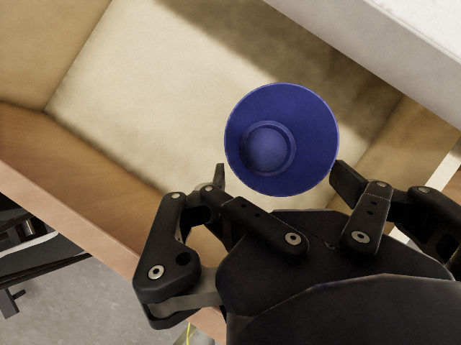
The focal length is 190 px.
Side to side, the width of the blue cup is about 3.1 inches.
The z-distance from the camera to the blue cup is 7.3 inches.
